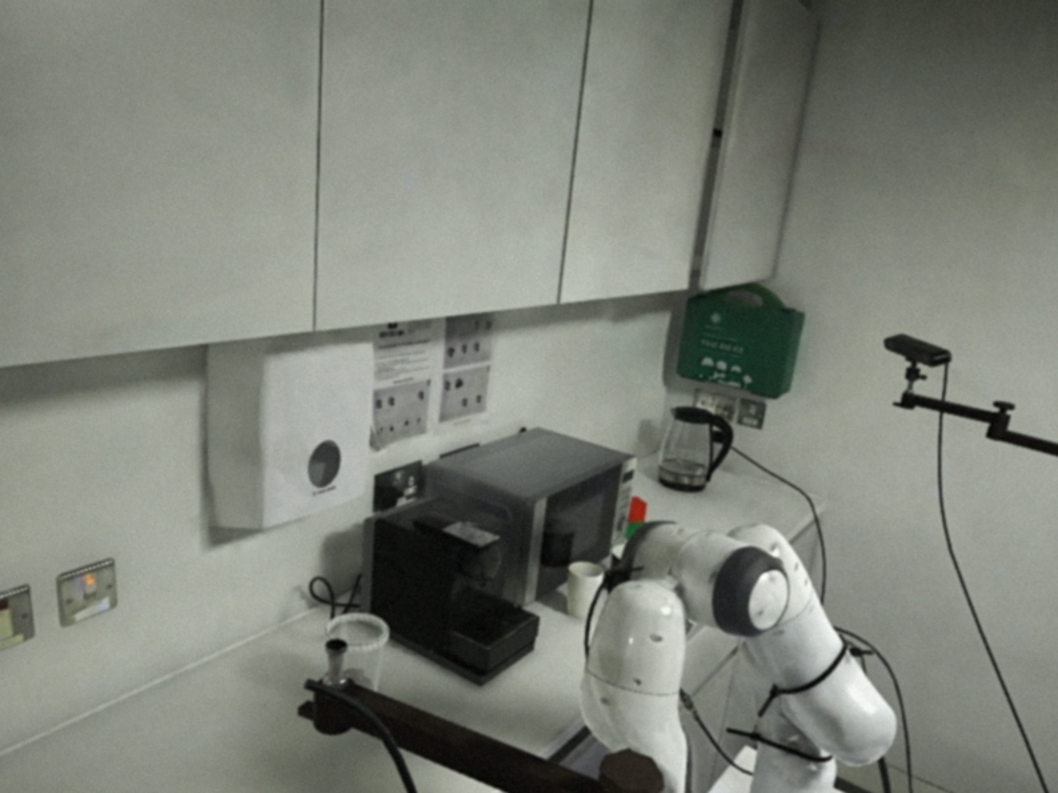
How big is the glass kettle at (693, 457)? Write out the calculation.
True size: about 23.2 cm
Opposite edges: (687, 484), (705, 409)
Size in the image = sqrt((705 - 687)^2 + (484 - 409)^2) = 77 px
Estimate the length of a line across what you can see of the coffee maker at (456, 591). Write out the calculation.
True size: about 26.0 cm
Opposite edges: (370, 609), (504, 582)
Size in the image = sqrt((504 - 370)^2 + (609 - 582)^2) = 137 px
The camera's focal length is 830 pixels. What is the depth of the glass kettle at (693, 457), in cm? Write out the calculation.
Depth = focal length * true size / size in the image = 830 * 23.2 / 77 = 250.1 cm
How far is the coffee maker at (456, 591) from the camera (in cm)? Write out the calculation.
Depth = focal length * true size / size in the image = 830 * 26.0 / 137 = 157.5 cm
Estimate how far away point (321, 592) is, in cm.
167.0
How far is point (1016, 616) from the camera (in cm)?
231.3
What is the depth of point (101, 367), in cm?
118.3
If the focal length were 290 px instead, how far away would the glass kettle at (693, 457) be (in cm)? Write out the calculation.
Depth = focal length * true size / size in the image = 290 * 23.2 / 77 = 87.4 cm
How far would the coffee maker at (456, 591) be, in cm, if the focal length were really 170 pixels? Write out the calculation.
Depth = focal length * true size / size in the image = 170 * 26.0 / 137 = 32.3 cm
